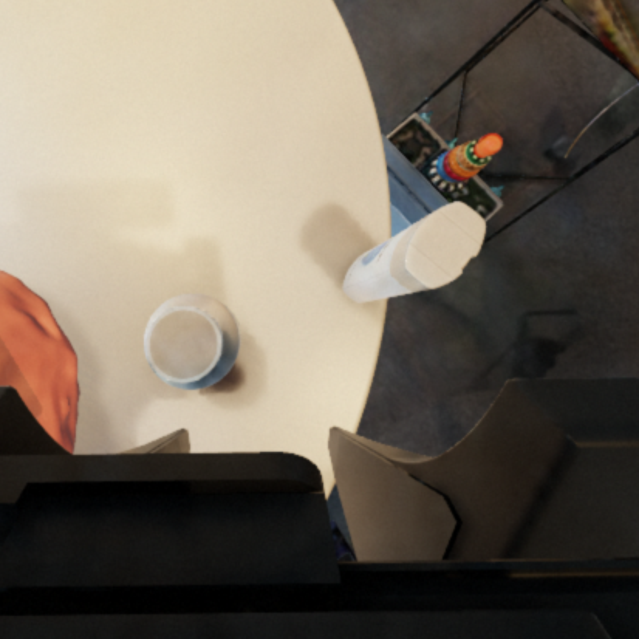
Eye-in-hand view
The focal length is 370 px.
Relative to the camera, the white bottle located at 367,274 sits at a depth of 23.6 centimeters.
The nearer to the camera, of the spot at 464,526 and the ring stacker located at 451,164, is the spot at 464,526.
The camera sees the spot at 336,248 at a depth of 29.5 centimeters.
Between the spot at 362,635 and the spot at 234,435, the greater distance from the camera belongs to the spot at 234,435.
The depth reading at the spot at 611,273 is 164.9 centimeters.
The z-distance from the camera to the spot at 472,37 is 152.5 centimeters.
